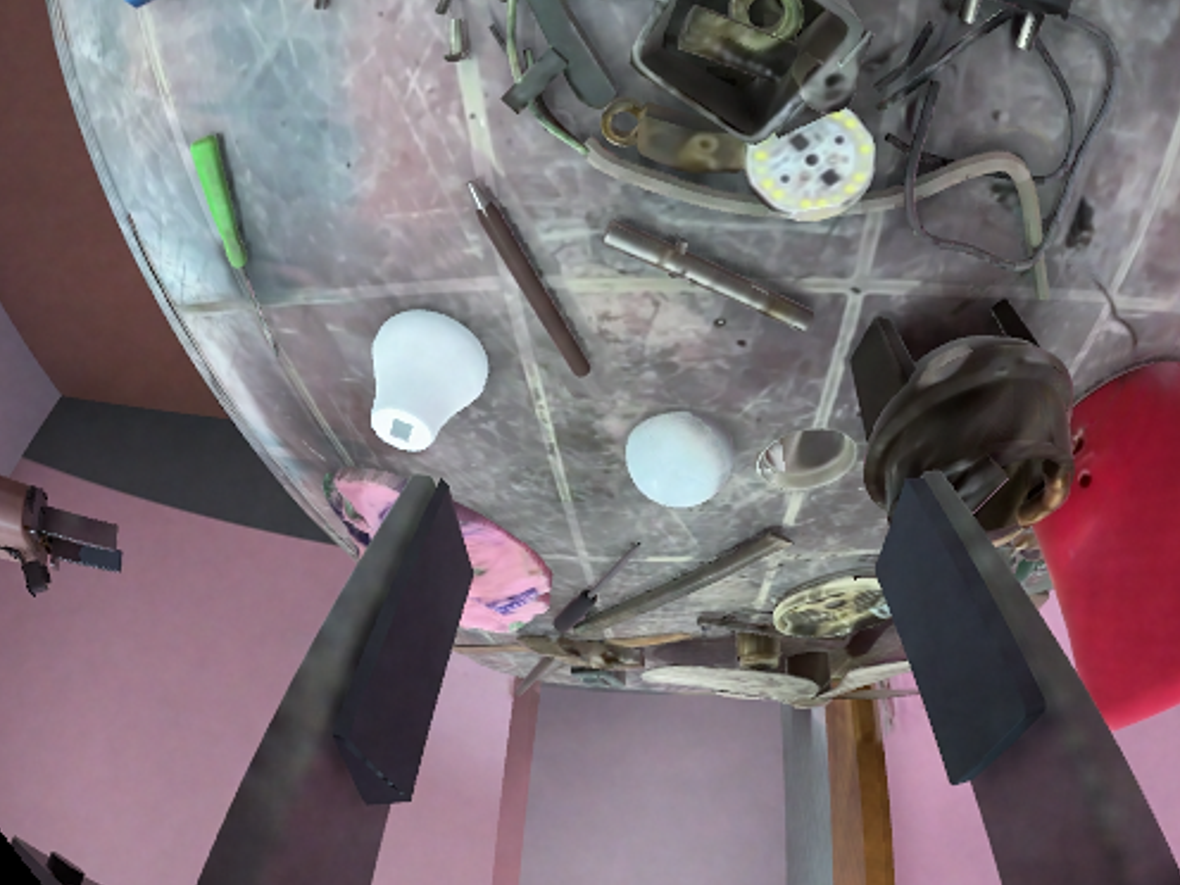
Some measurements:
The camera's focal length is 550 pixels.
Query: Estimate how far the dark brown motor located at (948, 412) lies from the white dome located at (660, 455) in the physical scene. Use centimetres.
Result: ~13.6cm.
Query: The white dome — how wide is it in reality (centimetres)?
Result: ~5.4cm.
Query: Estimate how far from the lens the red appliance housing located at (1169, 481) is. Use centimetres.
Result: ~18.6cm.
